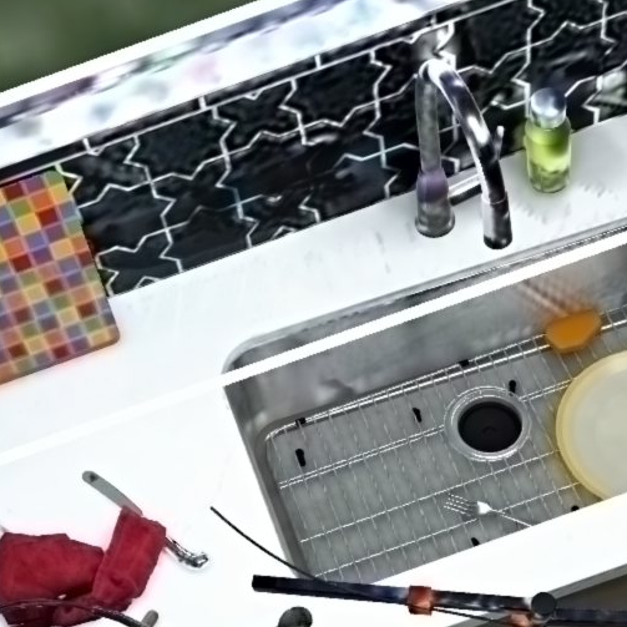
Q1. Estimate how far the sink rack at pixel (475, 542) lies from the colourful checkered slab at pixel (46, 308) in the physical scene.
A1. 70 cm

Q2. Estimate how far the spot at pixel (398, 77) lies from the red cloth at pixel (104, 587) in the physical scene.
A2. 78 cm

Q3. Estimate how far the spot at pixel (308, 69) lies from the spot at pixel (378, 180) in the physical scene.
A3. 28 cm

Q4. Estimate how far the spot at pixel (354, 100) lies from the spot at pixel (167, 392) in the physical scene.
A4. 47 cm

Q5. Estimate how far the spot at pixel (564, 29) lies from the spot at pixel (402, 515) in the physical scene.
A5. 72 cm

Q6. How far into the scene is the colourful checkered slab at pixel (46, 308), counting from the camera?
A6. 197 cm

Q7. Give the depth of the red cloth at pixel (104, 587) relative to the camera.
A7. 179 cm

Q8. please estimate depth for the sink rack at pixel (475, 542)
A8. 205 cm

